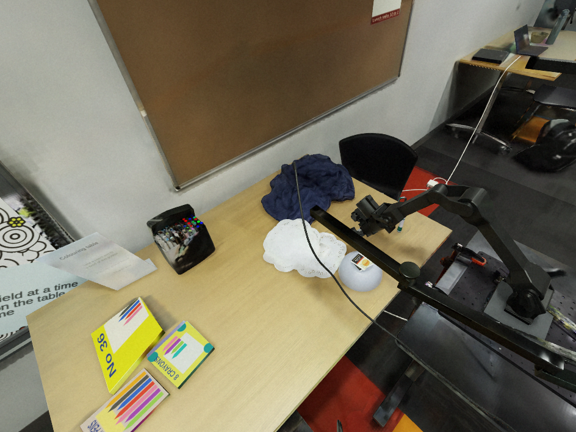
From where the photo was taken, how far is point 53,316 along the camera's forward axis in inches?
42.28

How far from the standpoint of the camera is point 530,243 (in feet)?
6.649

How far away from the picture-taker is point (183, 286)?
44.39 inches

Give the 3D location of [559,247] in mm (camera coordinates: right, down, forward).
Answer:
(1952, 226, 1986)

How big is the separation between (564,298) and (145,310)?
4.439ft

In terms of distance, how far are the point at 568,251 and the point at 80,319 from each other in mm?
2900

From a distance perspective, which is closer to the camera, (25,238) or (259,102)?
(25,238)

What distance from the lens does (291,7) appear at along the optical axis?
3.973 ft

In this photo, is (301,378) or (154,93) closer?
(301,378)

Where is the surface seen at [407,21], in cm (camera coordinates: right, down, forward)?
(76.4, -124.4, 179.3)

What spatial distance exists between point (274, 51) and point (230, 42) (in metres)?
0.232

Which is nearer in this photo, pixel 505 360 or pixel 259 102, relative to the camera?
pixel 505 360

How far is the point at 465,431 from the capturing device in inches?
51.81

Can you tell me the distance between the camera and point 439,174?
265.0 centimetres

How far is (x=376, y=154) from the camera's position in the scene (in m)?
1.750

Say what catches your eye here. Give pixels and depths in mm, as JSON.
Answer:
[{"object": "doily", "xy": [296, 242], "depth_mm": 1241}, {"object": "grey bowl", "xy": [354, 276], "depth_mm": 1039}, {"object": "sign", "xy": [117, 273], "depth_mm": 1104}]

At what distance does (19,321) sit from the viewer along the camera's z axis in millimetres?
1114

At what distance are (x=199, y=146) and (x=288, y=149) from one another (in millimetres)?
580
